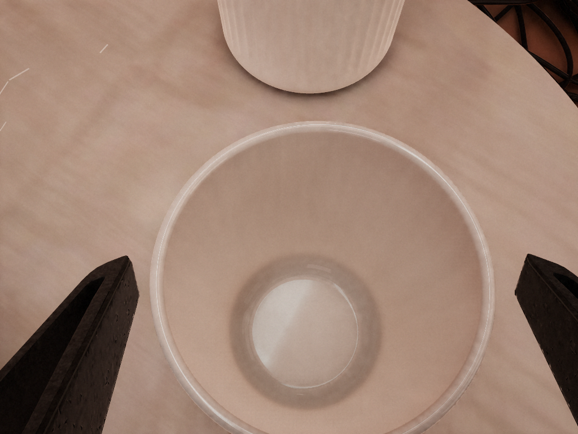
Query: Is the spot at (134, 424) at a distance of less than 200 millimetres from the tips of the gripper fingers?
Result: Yes
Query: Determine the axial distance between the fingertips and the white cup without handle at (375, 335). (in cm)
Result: 3.4 centimetres
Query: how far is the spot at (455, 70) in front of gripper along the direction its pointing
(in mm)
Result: 146 millimetres
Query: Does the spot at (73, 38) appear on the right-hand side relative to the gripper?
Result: No
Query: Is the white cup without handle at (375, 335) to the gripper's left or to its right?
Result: Right
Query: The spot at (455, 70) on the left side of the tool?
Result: No
